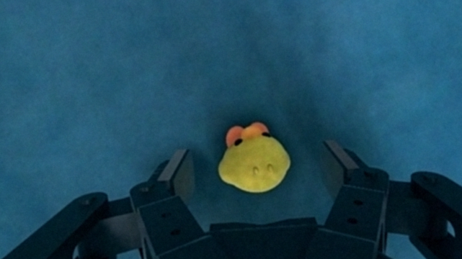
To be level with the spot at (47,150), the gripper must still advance 1.4 cm.
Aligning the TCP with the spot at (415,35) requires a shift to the right.
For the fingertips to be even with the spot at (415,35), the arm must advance 1.4 cm.
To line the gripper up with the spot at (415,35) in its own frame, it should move 8.5 cm to the right and 6.5 cm up.
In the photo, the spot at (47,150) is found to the left of the gripper.
